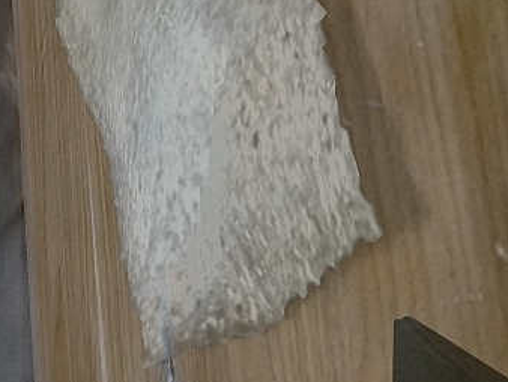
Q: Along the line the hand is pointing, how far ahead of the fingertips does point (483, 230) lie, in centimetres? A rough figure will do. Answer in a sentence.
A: The gripper's remaining advance to be level with point (483, 230) is 10 centimetres.
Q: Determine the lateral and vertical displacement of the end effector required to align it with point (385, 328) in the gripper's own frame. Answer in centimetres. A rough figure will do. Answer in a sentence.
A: The in-plane displacement from the gripper axis to point (385, 328) amounts to 8 centimetres to the right and 4 centimetres down.
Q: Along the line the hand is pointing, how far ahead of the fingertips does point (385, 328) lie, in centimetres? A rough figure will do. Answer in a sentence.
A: The gripper's remaining advance to be level with point (385, 328) is 14 centimetres.
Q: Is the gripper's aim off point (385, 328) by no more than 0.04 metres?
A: No
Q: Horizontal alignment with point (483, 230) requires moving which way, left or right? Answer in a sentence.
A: With respect to the fingers, point (483, 230) is located on the right.
